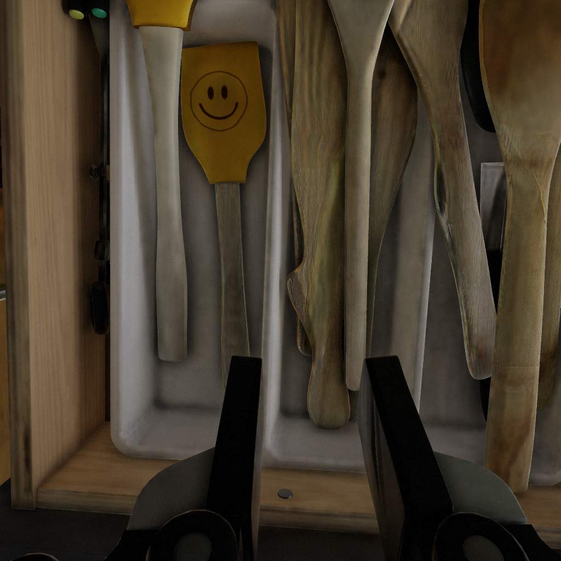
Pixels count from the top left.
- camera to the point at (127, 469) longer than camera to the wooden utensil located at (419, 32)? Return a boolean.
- true
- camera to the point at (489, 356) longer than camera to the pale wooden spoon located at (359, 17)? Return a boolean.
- true
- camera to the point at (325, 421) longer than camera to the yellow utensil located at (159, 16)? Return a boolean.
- true
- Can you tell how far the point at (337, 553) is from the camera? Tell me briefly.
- 22.0cm from the camera.
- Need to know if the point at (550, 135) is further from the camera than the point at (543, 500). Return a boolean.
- false
